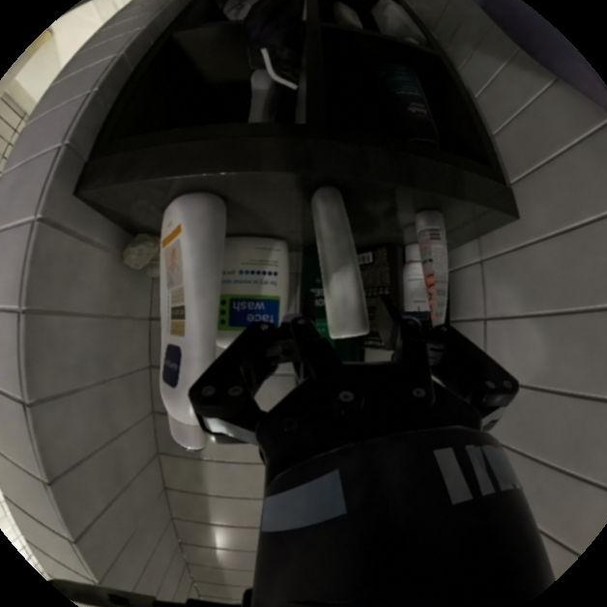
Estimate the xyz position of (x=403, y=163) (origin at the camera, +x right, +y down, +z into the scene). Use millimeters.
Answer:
(85, -118, 186)

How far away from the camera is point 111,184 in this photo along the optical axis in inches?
6.32

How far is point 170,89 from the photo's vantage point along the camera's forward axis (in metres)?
0.252

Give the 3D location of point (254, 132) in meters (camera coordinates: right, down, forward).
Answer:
(-0.040, -0.140, 0.178)

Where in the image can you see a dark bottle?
[402,113]

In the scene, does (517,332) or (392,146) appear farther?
(517,332)

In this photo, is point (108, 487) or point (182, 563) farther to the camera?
point (182, 563)

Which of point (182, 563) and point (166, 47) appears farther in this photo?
point (182, 563)

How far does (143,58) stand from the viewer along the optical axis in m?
0.178

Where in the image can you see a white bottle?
(189, 333)

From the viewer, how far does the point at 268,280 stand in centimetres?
30.9

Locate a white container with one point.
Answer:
(331, 222)

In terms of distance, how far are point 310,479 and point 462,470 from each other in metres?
0.030

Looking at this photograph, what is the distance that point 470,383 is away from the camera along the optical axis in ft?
0.366

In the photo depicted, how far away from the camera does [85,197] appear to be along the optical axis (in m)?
0.166

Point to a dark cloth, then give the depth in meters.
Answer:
(275,48), 0.224 meters

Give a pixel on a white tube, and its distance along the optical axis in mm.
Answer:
(436,242), 212 mm

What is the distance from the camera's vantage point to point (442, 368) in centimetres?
12.9

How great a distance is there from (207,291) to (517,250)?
0.308 m

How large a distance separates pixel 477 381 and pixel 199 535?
1.743 ft

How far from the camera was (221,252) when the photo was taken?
0.641 feet

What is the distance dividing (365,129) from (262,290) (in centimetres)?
37.6
